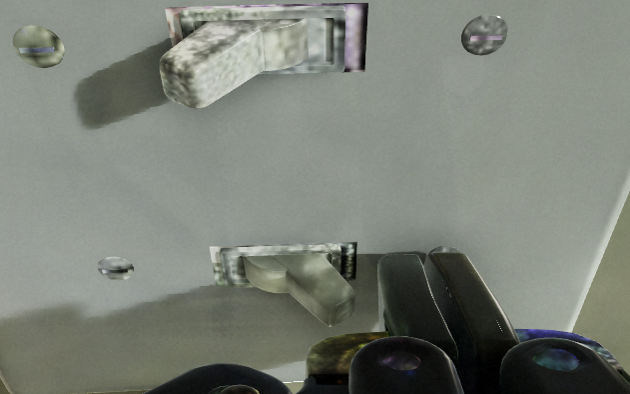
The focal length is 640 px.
I'd like to know which is nearer the camera: pixel (x=584, y=327) or the light switch toggle at (x=271, y=272).
=> The light switch toggle at (x=271, y=272).
The light switch toggle at (x=271, y=272) is how far from pixel (x=187, y=15)?
=> 2 inches.
What is the distance between the camera and pixel (x=187, y=15)?
=> 3 inches.
How far is pixel (x=312, y=193) from where the picture was taken?
=> 4 inches.
depth of pixel (x=42, y=3)
=> 3 inches.
Give the depth of pixel (x=115, y=181) relative to the camera.
=> 4 inches.
